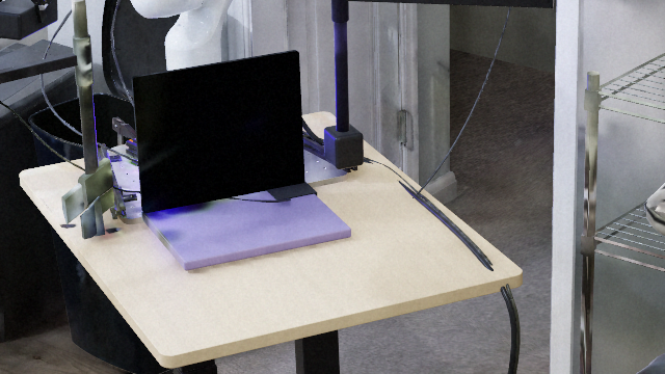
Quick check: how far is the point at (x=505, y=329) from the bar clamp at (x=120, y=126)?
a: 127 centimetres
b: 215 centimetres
a
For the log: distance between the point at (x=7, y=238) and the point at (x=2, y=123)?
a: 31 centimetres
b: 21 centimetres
a
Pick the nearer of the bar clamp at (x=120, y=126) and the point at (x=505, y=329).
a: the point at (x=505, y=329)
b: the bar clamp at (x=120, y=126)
b
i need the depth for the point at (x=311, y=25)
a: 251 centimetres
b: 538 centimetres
b
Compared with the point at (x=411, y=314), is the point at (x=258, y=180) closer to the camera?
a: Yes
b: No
a
